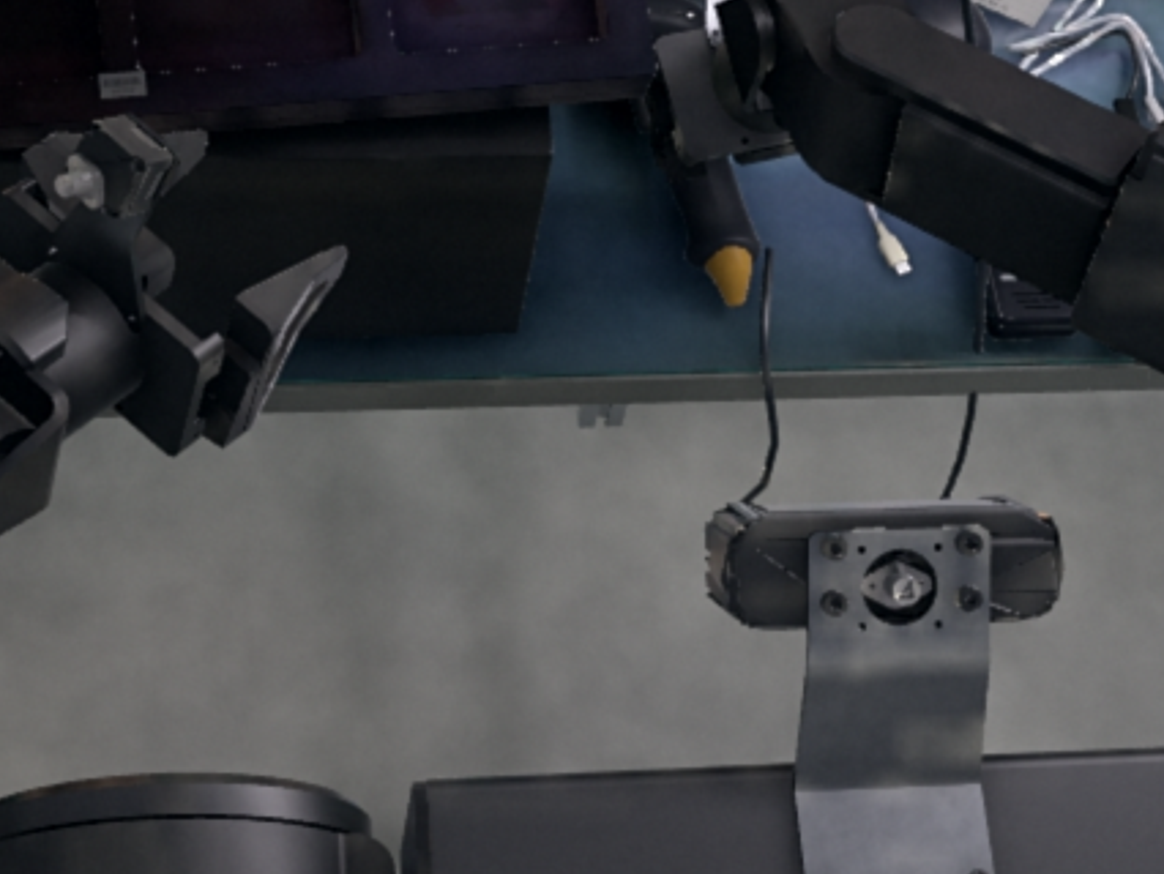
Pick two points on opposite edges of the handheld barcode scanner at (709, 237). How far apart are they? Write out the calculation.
Physical span ≈ 3.8 cm
Opposite edges: (686, 246), (751, 222)
Span in the image = sqrt((751 - 686)^2 + (246 - 222)^2) = 69 px
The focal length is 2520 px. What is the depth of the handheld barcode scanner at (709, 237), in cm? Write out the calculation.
Distance = focal length * physical span / span in the image = 2520 * 3.8 / 69 = 138.8 cm
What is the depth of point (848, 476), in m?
2.280
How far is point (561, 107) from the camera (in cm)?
142.9
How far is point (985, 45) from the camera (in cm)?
145.1
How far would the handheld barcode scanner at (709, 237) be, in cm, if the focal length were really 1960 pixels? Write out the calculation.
Distance = focal length * physical span / span in the image = 1960 * 3.8 / 69 = 107.9 cm
